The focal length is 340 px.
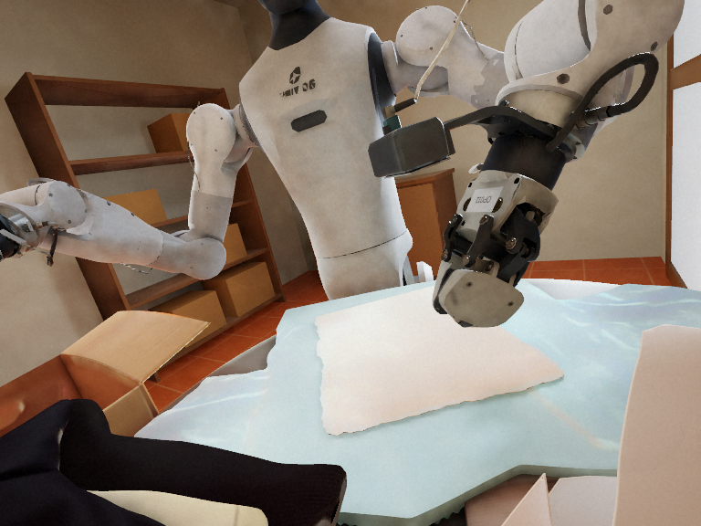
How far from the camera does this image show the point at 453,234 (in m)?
0.30

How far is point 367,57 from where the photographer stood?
2.033 ft

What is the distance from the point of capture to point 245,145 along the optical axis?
0.78m

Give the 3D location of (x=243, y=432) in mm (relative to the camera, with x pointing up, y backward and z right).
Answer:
(-168, -341, -106)

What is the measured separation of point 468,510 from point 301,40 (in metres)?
0.72

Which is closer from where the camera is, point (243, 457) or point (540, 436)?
point (243, 457)

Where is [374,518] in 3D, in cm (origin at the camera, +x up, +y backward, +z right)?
(-16.8, -22.6, 1.6)

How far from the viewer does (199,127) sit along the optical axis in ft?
2.44

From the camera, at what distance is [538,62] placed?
0.911ft

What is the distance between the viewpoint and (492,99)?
58.3 centimetres

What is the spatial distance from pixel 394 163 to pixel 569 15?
0.17 m

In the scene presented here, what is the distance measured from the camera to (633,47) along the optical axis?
0.754 ft

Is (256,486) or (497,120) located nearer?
(256,486)

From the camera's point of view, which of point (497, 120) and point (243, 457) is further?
point (497, 120)

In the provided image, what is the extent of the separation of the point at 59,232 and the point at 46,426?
493 mm

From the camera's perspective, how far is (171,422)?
386 millimetres

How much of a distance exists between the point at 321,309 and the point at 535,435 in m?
0.41
